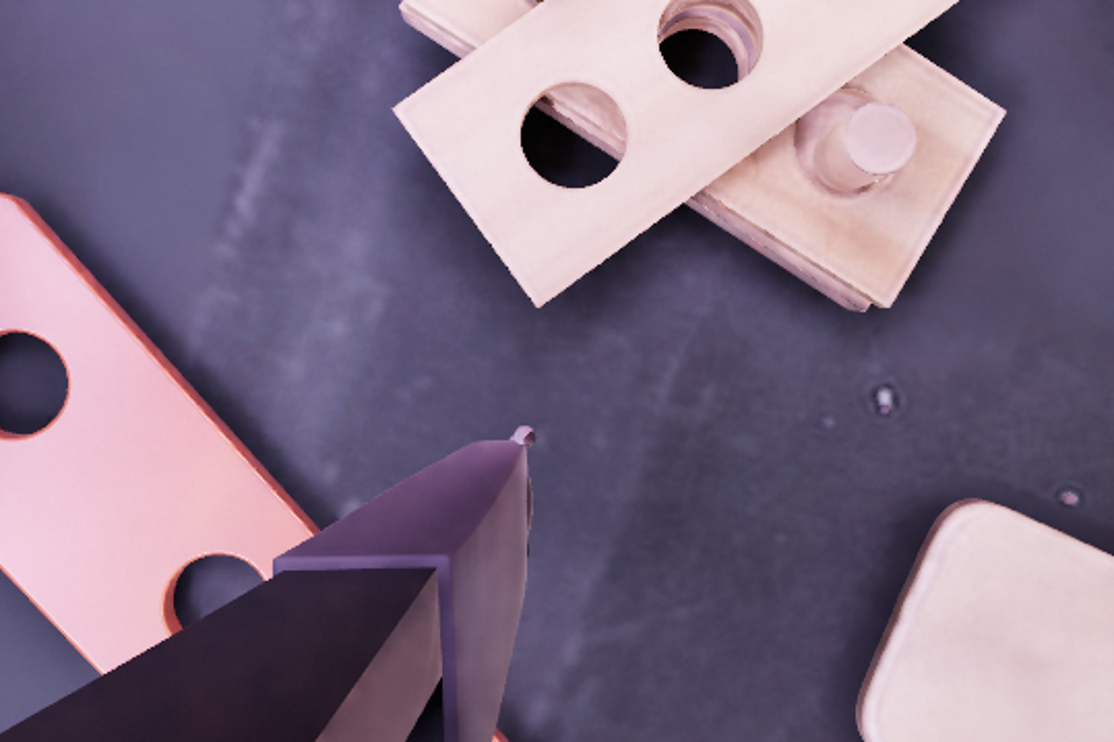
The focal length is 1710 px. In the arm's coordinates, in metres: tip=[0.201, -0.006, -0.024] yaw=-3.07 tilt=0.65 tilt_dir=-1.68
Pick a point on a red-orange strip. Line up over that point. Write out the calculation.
Red-orange strip: at (137, 426)
Where the gripper would land: (752, 406)
Gap right in the image ~ -0.076 m
Gap up in the image ~ -0.002 m
Image right, in the arm's axes = (cos(yaw), sin(yaw)) = (cos(-3.07), sin(-3.07)) = (-0.997, -0.072)
Image up, in the arm's axes = (-sin(yaw), cos(yaw)) = (0.072, -0.997)
Move = gap right * image right + gap up * image up = -0.076 * (-0.997, -0.072) + (-0.002) * (0.072, -0.997) = (0.076, 0.007) m
New position = tip + move = (0.201, -0.006) + (0.076, 0.007) = (0.277, 0.001) m
Length of the move = sqrt(0.076**2 + 0.007**2) = 0.076 m
Lined up before the move (within 0.02 m)? 0.076 >= 0.02, so no
